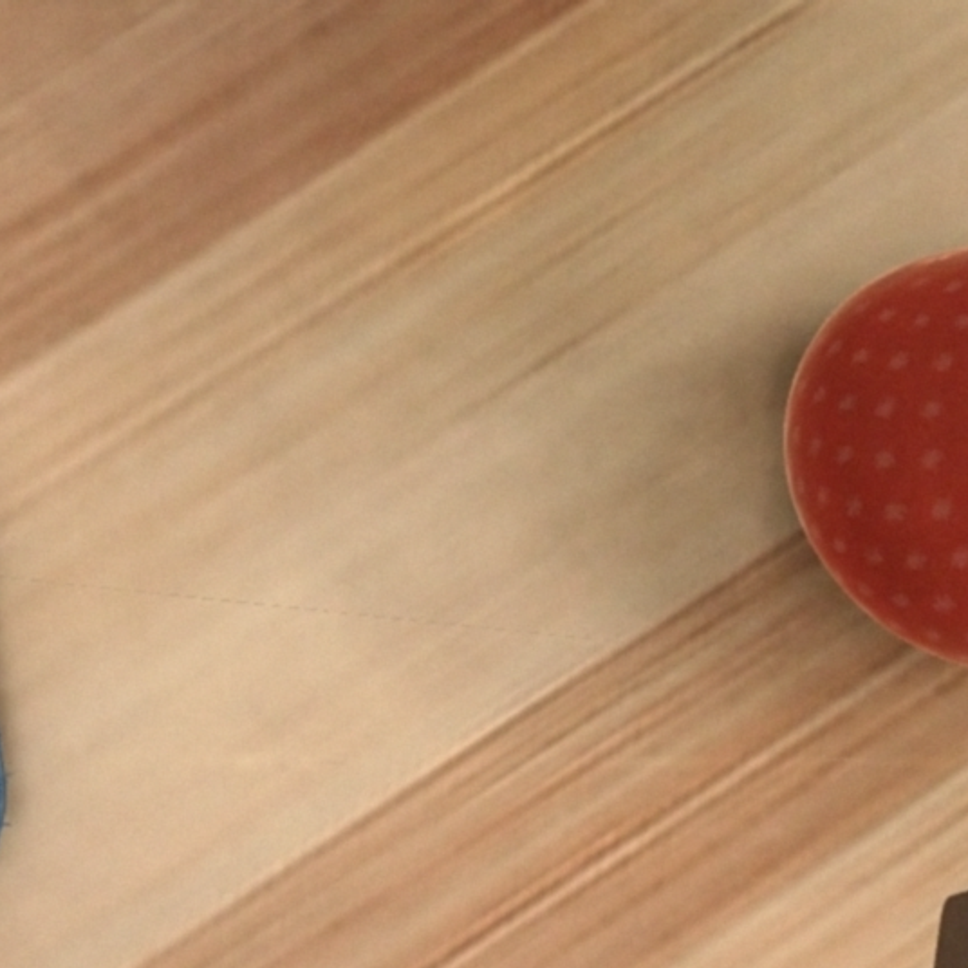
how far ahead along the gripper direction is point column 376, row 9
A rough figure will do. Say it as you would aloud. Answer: Eleven centimetres.
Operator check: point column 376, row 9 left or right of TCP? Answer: Left.
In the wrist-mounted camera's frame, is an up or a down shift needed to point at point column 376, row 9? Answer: Up.
